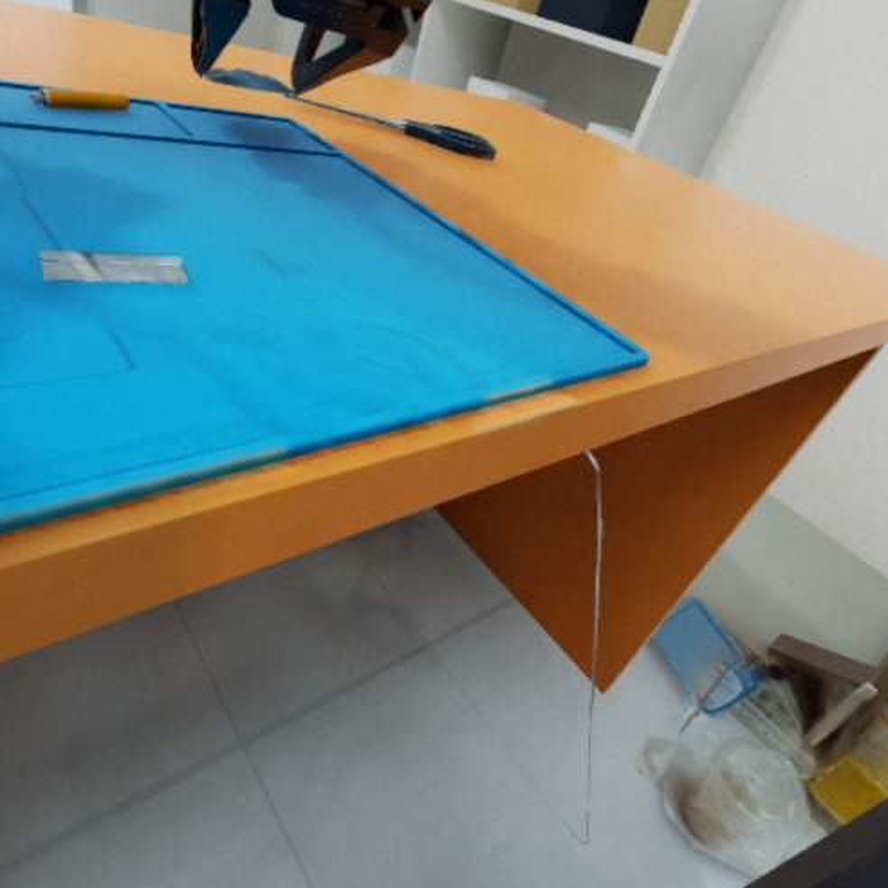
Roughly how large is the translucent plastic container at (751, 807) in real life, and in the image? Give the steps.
Physical size ≈ 10.1 cm
Edges: (718, 821), (772, 767)
Size in pixels = √((772 − 718)² + (821 − 767)²) = 76 px
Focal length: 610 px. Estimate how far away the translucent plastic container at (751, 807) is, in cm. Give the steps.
Depth = focal length × physical size / size in pixels = 610 × 10.1 / 76 = 81.1 cm
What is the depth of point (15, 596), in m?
0.104
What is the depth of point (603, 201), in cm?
46.6
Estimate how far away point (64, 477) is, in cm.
11.4
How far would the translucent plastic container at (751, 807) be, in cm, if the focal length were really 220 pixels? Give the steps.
Depth = focal length × physical size / size in pixels = 220 × 10.1 / 76 = 29.2 cm
